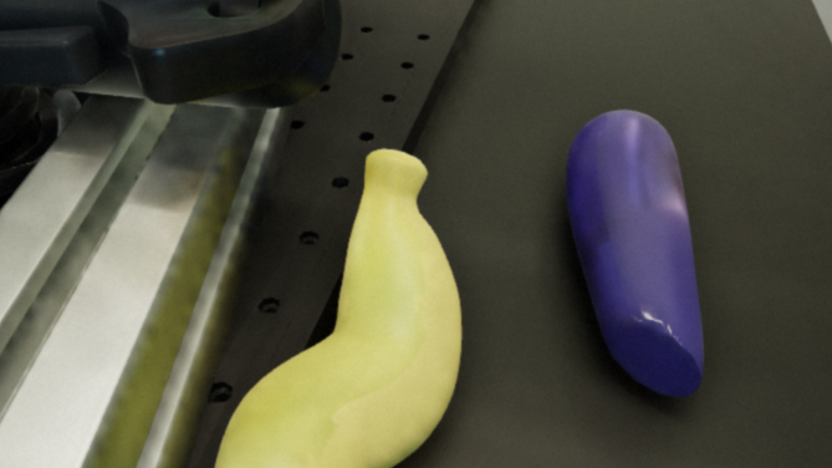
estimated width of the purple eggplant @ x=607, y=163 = 28 millimeters
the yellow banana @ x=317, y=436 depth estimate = 111 millimeters
